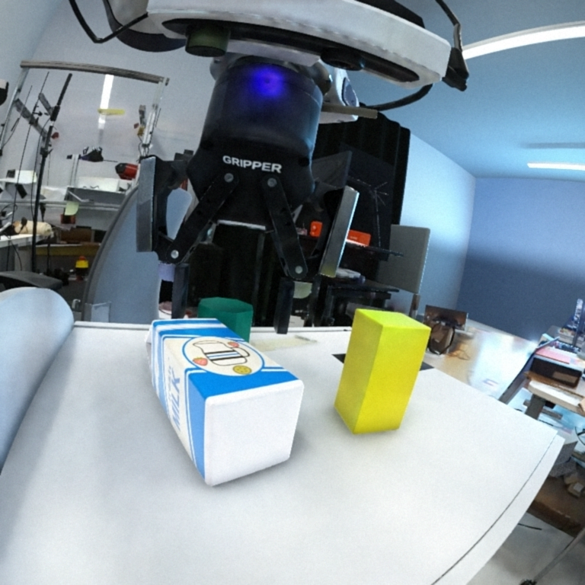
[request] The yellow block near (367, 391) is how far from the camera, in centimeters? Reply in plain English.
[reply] I'd estimate 12.9 centimeters.
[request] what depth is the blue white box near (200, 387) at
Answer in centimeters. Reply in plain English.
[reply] Somewhere near 8.7 centimeters.
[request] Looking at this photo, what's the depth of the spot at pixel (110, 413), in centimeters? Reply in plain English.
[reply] Estimated at 11.1 centimeters.
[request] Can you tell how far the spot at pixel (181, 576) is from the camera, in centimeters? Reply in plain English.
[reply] The depth is 4.8 centimeters.
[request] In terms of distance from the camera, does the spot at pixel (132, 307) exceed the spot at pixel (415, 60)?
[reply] Yep.
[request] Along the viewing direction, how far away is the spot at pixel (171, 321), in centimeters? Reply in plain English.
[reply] Roughly 14.1 centimeters.
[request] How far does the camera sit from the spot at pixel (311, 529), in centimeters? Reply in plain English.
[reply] The depth is 7.4 centimeters.
